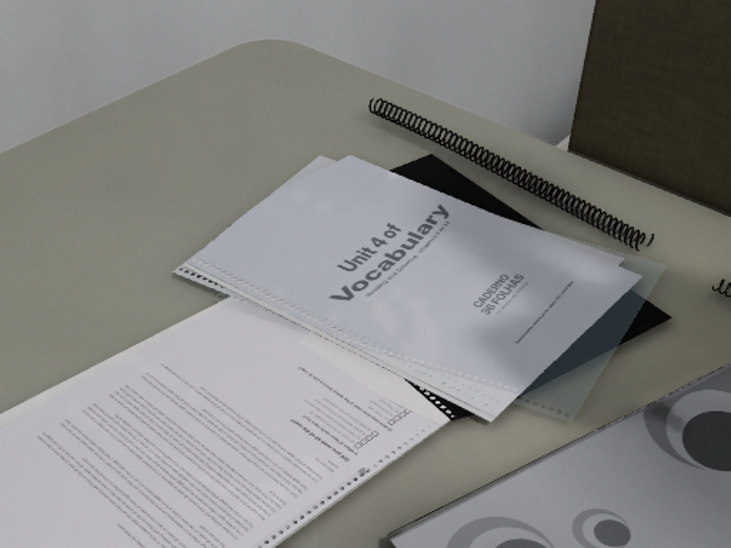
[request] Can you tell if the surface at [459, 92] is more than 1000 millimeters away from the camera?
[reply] yes
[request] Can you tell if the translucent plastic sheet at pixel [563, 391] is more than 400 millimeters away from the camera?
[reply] yes
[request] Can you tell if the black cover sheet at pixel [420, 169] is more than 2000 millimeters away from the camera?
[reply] no
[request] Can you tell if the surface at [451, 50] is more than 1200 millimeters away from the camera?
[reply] yes
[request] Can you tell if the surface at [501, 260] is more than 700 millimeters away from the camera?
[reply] yes
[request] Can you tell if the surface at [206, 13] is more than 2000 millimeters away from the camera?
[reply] no
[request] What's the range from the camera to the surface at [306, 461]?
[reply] approximately 902 millimeters
